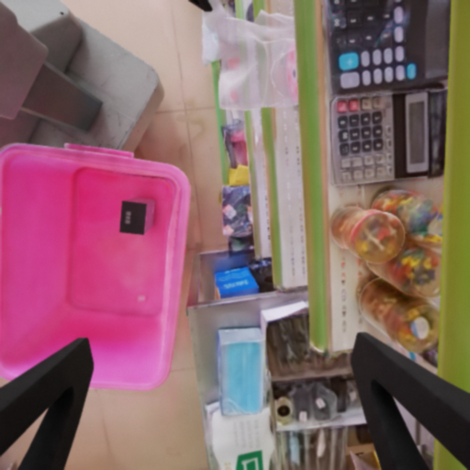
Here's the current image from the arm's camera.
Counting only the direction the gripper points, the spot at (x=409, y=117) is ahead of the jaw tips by 349 mm.
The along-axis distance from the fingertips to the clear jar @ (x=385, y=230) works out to 251 mm.
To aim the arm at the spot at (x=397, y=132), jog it 226 mm to the right and 21 mm up.
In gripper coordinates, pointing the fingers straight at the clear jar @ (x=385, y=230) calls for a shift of 185 mm to the right and 74 mm down.
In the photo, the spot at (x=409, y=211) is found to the right of the gripper.
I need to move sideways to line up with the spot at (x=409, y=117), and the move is 239 mm to the right.
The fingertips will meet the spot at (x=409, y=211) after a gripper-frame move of 222 mm to the right, 59 mm down and 272 mm forward.
